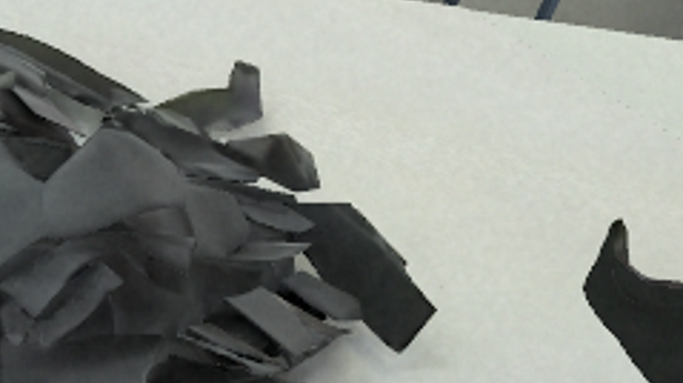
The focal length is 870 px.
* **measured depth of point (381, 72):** 110.9 cm
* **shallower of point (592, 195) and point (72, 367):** Point (72, 367)
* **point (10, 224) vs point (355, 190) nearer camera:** Point (10, 224)
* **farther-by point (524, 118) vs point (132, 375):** 76.7 cm
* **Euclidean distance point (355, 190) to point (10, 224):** 42.4 cm
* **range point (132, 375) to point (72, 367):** 2.9 cm
